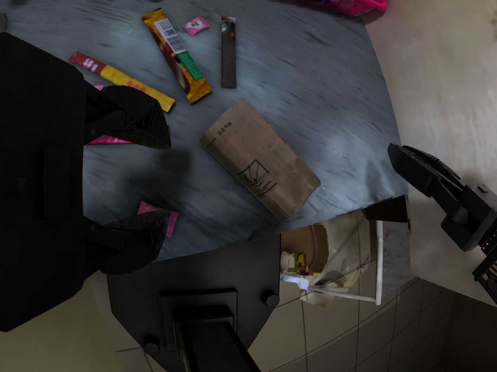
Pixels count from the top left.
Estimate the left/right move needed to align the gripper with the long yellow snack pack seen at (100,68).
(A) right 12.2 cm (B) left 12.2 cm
(B)
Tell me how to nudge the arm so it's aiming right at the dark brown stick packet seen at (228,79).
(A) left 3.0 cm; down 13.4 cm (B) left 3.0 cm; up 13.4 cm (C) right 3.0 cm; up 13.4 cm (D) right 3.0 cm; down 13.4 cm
(C)
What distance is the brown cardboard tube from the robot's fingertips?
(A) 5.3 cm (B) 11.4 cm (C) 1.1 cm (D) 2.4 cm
(B)
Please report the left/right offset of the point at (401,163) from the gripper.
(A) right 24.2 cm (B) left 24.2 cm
(A)
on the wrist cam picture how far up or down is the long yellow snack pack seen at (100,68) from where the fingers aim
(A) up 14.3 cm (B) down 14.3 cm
(A)
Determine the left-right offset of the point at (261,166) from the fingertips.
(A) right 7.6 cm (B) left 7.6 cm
(A)
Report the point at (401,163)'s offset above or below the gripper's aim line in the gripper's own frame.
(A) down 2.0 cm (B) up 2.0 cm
(B)
